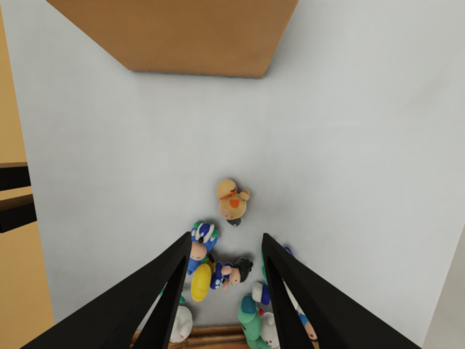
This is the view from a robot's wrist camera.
viewer distance to the toy figurine near [239, 272] - 6.9 inches
forward reach from the fingertips to the dinosaur figurine near [247, 310] - 1.3 inches
the dinosaur figurine near [247, 310] left-right relation to gripper - right
the tan animal figurine near [232, 209] observed depth - 6.0 inches
sideways and up-down TCP shift to the toy figurine near [239, 272] - right by 0.5 inches / down by 3.8 inches
fingertips to point [169, 53] - 6.6 inches
